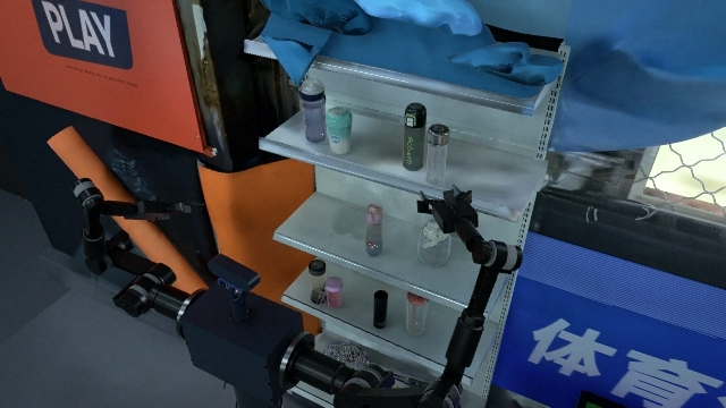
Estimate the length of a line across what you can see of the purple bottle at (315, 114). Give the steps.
Physical size ≈ 22.6 cm
Opposite edges: (310, 78), (319, 142)
Size in the image = √((319 − 310)² + (142 − 78)²) = 65 px
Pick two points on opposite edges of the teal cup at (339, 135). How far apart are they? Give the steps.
Physical size ≈ 16.0 cm
Opposite edges: (339, 106), (339, 153)
Size in the image = 153 − 106 = 47 px
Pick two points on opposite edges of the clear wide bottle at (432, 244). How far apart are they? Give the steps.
Physical size ≈ 13.5 cm
Opposite edges: (420, 232), (446, 258)
Size in the image = √((446 − 420)² + (258 − 232)²) = 37 px
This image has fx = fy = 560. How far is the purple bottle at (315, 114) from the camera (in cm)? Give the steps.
Distance from the camera = focal length × physical size / size in the image = 560 × 22.6 / 65 = 194.7 cm
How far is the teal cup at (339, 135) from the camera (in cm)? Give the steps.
Distance from the camera = focal length × physical size / size in the image = 560 × 16.0 / 47 = 190.6 cm
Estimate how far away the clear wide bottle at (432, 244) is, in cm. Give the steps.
Distance from the camera = focal length × physical size / size in the image = 560 × 13.5 / 37 = 204.3 cm
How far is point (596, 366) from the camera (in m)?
2.29
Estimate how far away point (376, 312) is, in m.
2.26
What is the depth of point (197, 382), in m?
2.91
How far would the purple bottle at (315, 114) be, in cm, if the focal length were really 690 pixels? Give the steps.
Distance from the camera = focal length × physical size / size in the image = 690 × 22.6 / 65 = 239.9 cm
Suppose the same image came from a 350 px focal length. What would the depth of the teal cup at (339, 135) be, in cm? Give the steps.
Distance from the camera = focal length × physical size / size in the image = 350 × 16.0 / 47 = 119.1 cm
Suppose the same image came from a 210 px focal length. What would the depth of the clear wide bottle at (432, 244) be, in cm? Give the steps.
Distance from the camera = focal length × physical size / size in the image = 210 × 13.5 / 37 = 76.6 cm
